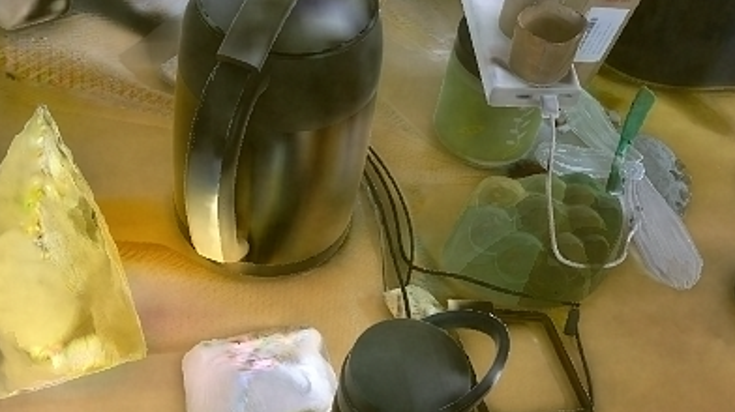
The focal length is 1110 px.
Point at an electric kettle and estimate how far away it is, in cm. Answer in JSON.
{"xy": [300, 36], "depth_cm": 74.2}
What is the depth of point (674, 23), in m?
1.013
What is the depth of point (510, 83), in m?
0.870
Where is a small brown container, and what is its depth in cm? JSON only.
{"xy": [544, 60], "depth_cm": 84.4}
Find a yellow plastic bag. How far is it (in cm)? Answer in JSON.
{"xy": [15, 338], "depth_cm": 72.3}
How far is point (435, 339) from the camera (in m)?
0.599
